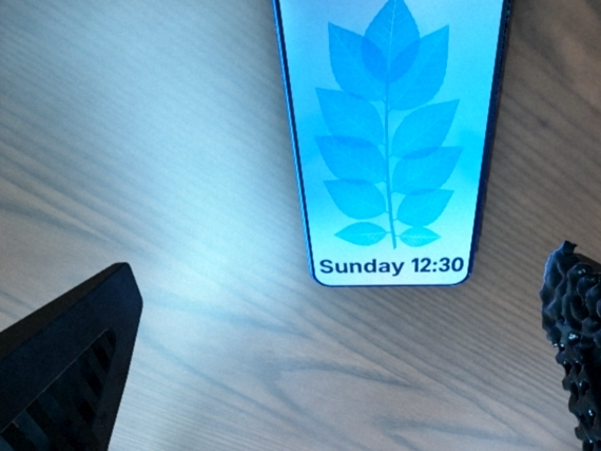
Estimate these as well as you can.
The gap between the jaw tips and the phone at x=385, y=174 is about 83 mm.
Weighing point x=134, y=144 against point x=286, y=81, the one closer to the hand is point x=286, y=81.
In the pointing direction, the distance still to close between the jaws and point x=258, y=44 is 89 mm.
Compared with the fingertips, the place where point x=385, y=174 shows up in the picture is higher.
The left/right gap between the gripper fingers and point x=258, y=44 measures 30 mm left.
